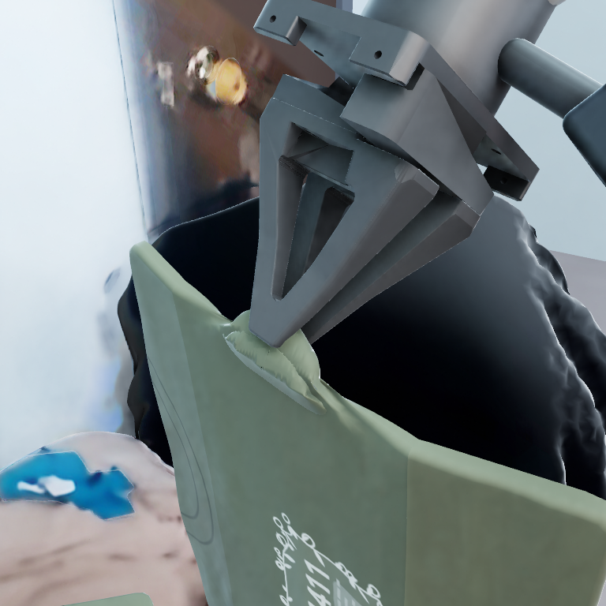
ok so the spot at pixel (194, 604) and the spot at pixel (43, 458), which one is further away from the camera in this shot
The spot at pixel (43, 458).
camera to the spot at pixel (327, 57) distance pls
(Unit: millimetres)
Roughly 279 mm.
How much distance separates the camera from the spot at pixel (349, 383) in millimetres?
Roughly 1045 mm.
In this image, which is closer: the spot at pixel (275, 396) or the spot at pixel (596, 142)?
The spot at pixel (596, 142).
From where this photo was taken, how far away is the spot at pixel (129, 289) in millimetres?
Roughly 1173 mm.
